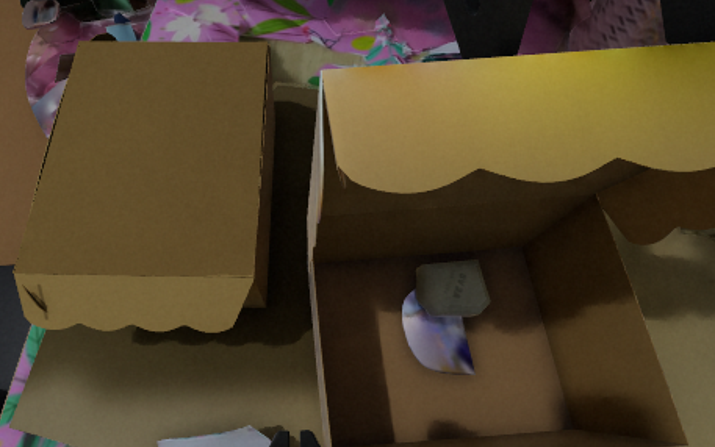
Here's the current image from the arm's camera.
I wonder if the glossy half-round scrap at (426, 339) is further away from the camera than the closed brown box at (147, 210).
Yes

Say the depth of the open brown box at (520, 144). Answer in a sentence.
The distance from the camera to the open brown box at (520, 144) is 90 mm.

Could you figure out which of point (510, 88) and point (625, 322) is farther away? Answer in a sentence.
Of point (510, 88) and point (625, 322), the one farther from the camera is point (625, 322).

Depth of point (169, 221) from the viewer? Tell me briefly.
Point (169, 221) sits 182 mm from the camera.

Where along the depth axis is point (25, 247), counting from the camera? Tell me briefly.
From the lens, point (25, 247) is about 165 mm away.

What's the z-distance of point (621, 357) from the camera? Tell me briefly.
Point (621, 357) is at a depth of 208 mm.

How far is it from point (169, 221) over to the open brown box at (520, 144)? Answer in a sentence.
In the real scene, point (169, 221) and the open brown box at (520, 144) are separated by 154 mm, point to point.

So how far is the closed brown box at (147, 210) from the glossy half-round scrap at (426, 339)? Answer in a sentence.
Measured point to point, the closed brown box at (147, 210) and the glossy half-round scrap at (426, 339) are 169 mm apart.

